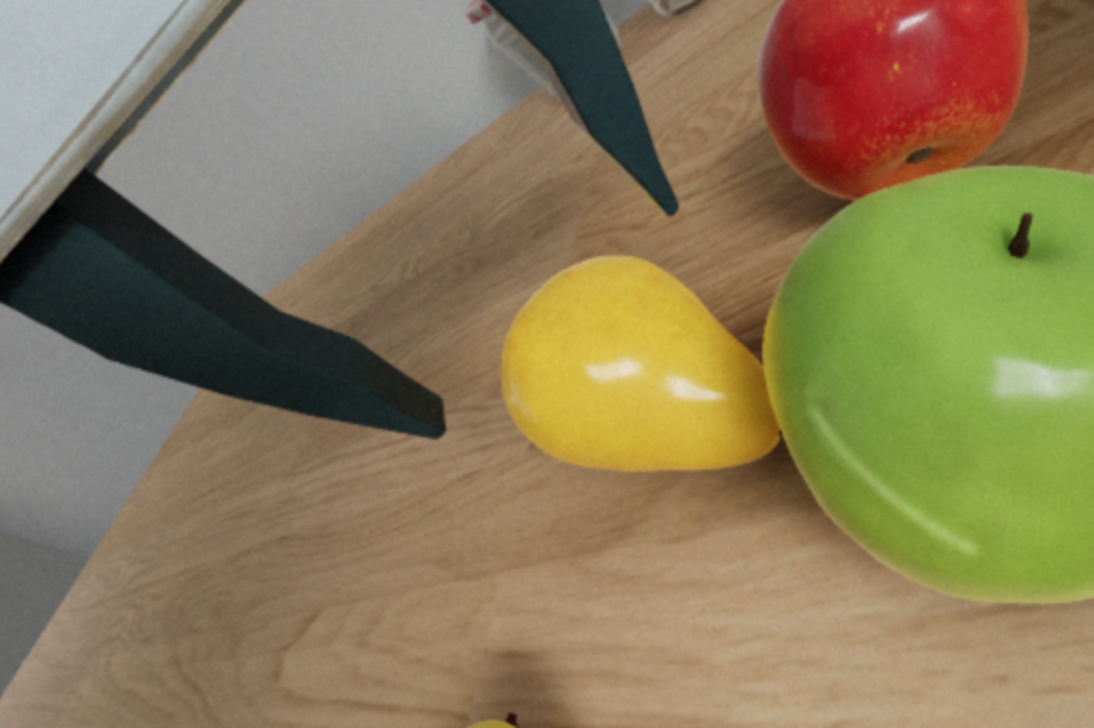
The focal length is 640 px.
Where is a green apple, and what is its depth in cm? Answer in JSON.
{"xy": [1019, 360], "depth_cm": 8.6}
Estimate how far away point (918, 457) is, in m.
0.09
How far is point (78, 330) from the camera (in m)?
0.13
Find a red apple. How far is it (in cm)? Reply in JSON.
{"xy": [916, 22], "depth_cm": 16.4}
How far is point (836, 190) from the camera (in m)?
0.20
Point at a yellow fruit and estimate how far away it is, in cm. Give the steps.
Pixel: (651, 341)
Edges: (501, 364), (759, 364)
Size in the image = 759 - 501 = 258 px
Real size ~ 7.4 cm
Depth = focal length * real size / size in the image = 640 * 7.4 / 258 = 18.4 cm
